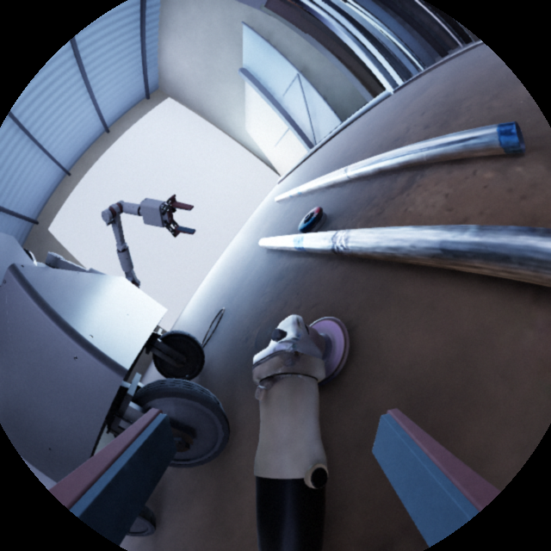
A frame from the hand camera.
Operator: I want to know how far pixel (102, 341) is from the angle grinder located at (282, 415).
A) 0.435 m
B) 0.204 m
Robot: B
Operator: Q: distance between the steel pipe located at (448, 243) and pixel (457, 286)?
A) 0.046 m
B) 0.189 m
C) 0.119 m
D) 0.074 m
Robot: A
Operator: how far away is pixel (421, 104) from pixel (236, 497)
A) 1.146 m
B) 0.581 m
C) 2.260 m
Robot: A
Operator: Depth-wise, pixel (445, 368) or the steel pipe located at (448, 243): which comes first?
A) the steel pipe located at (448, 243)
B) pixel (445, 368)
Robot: B
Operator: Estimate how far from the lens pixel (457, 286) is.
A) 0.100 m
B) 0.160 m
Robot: B
